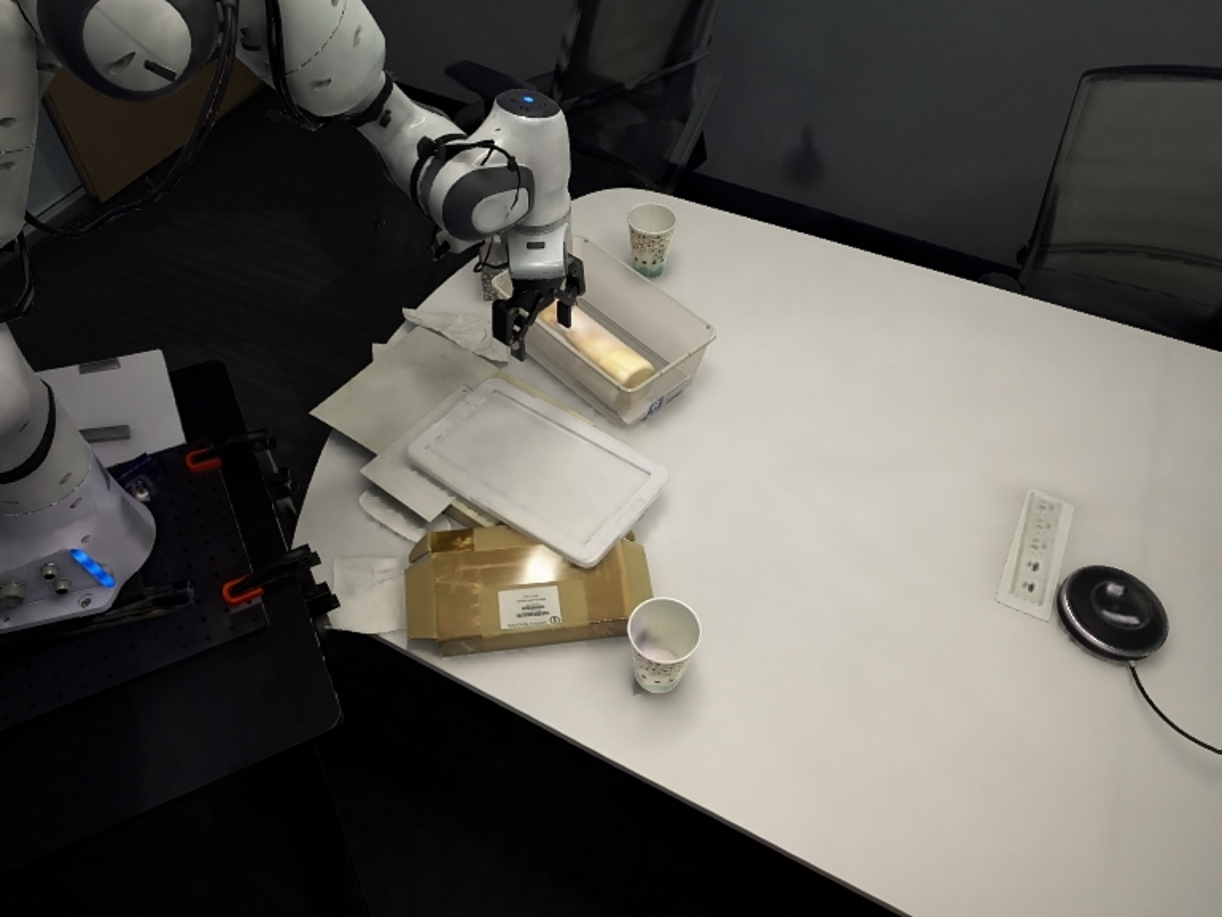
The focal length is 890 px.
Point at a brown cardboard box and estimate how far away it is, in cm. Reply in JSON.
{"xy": [509, 604], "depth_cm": 113.6}
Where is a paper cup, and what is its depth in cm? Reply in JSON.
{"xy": [669, 626], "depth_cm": 111.7}
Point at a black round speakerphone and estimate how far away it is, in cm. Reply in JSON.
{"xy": [1092, 604], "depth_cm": 118.7}
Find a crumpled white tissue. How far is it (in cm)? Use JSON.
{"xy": [467, 333], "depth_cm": 146.1}
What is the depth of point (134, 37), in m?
0.60
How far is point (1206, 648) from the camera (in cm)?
119.2
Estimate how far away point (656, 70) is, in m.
2.05
